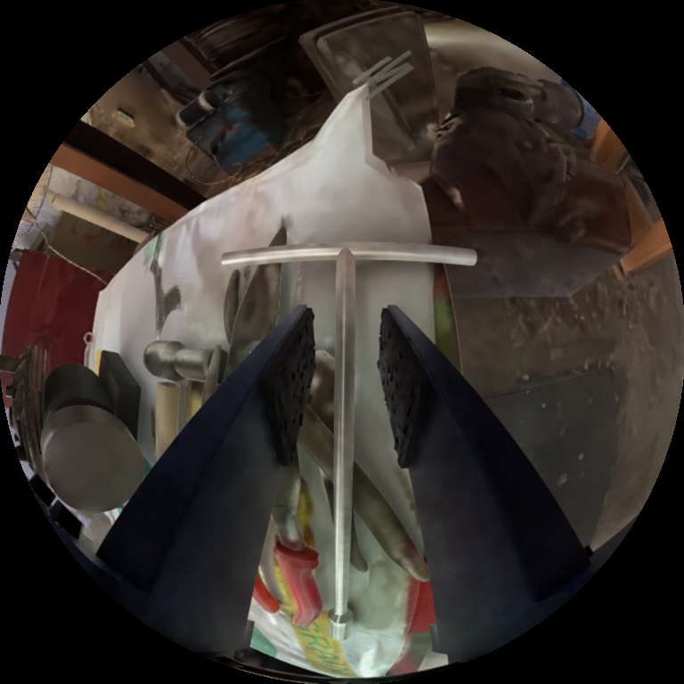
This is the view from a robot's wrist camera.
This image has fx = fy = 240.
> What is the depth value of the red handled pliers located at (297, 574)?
Looks like 8.4 centimetres.
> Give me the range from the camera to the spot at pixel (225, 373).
The spot at pixel (225, 373) sits about 12.4 centimetres away.
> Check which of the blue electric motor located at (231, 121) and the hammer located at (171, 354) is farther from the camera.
The blue electric motor.
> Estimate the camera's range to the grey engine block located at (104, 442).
Around 11.4 centimetres.
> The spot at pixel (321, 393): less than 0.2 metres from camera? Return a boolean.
true
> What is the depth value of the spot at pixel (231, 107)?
Close to 19.6 centimetres.
